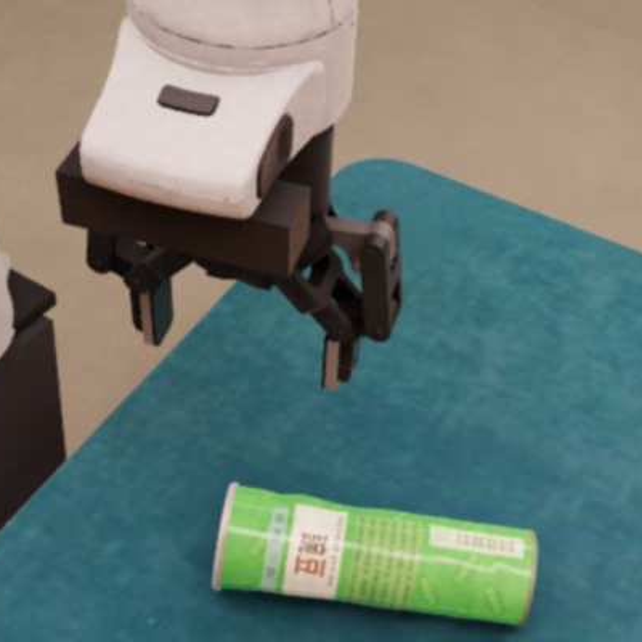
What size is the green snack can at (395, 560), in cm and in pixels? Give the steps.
True size: about 20.0 cm
Endpoints: (226, 536), (534, 580)
Size in the image = sqrt((534 - 226)^2 + (580 - 536)^2) = 311 px
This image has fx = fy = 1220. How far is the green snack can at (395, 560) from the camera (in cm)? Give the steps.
Distance from the camera = focal length * true size / size in the image = 1220 * 20.0 / 311 = 78.5 cm
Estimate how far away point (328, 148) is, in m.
0.509
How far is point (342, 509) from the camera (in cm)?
79.9
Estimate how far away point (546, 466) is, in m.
0.935
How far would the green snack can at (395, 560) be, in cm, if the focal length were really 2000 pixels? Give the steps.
Distance from the camera = focal length * true size / size in the image = 2000 * 20.0 / 311 = 128.6 cm
